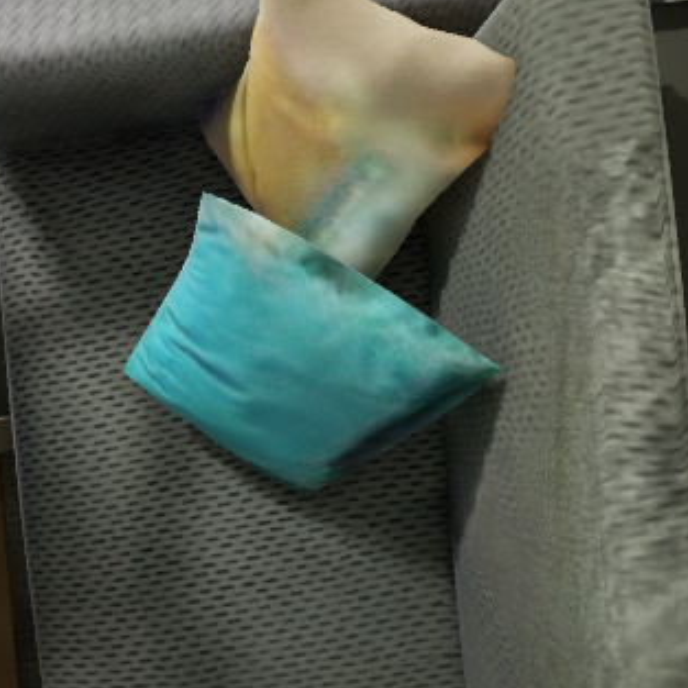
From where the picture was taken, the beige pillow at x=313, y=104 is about 80 cm away.
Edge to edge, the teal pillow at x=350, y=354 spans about 27 cm.
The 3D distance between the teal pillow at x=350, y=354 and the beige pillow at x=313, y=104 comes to 23 cm.
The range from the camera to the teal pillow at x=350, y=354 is 78 cm.
